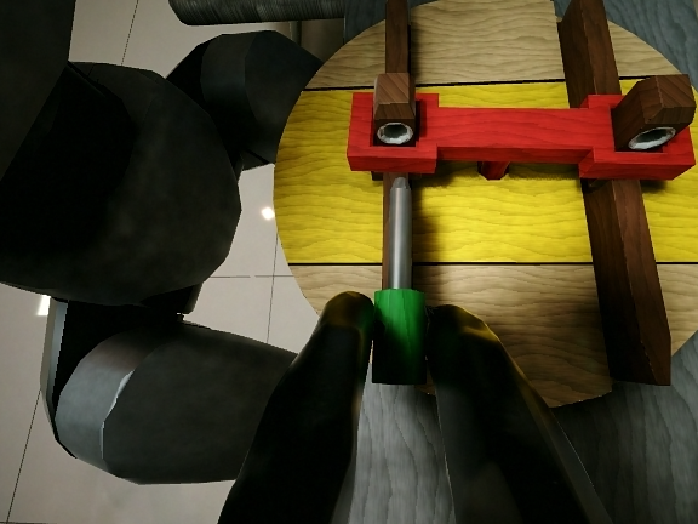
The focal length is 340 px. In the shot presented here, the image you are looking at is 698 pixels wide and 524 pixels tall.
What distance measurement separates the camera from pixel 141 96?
0.193m

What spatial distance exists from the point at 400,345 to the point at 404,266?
0.023 meters

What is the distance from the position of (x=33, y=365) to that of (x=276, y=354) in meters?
1.087

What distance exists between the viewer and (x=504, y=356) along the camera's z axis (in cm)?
6.5

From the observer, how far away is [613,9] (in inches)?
6.63

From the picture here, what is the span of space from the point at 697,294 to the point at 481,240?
8.4 cm

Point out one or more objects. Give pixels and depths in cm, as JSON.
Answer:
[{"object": "peg", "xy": [396, 346], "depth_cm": 9.0}, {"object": "red wooden bar", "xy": [492, 147], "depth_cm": 11.8}, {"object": "batten", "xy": [635, 303], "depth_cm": 10.5}]

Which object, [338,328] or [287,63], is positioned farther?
[287,63]

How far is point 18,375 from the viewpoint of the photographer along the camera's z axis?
995mm

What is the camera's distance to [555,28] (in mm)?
158

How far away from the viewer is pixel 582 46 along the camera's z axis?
13.8cm

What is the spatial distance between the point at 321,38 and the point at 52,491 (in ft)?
4.788

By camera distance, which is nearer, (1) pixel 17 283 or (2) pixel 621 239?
(2) pixel 621 239

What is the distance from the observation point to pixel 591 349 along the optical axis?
11.9 cm

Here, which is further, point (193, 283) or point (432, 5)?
point (193, 283)

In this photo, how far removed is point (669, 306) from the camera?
0.118 m

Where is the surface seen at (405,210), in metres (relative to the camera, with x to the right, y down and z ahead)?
(0.018, -0.016, 0.105)

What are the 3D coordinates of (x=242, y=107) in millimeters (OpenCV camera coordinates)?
(-73, -109, 249)
